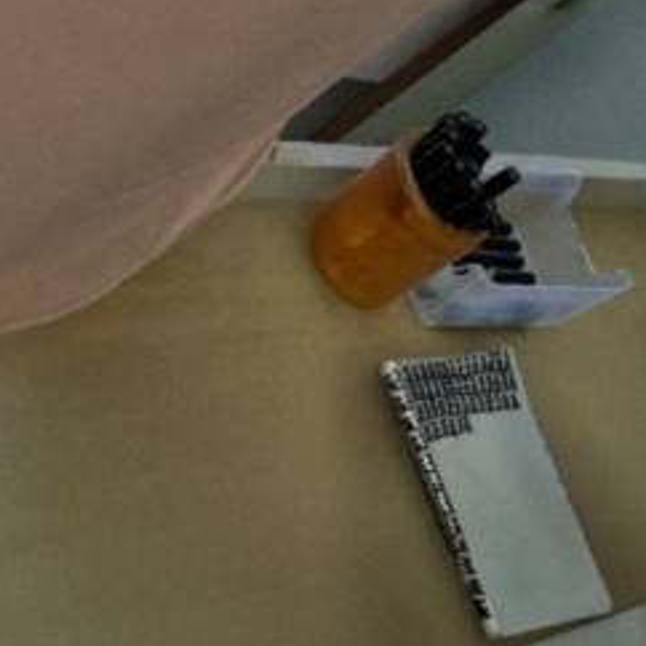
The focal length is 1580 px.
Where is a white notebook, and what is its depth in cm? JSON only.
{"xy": [513, 508], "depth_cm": 115.9}
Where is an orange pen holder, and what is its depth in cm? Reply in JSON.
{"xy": [359, 260], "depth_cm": 114.5}
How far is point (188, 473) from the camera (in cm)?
98.6
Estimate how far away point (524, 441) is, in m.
1.210
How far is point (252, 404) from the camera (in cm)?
105.6
